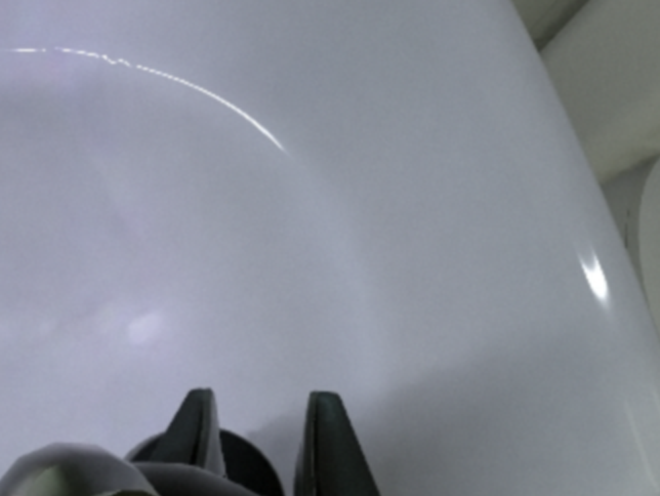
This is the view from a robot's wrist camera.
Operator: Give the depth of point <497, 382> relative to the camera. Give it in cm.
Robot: 33.6 cm
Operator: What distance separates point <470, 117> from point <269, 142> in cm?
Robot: 11.1 cm
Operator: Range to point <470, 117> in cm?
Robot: 37.7 cm
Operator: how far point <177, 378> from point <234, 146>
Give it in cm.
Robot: 13.2 cm
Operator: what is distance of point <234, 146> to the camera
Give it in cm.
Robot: 35.2 cm
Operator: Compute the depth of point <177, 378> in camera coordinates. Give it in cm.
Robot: 38.5 cm
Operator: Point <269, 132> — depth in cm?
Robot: 34.7 cm
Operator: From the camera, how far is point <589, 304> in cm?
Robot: 35.9 cm
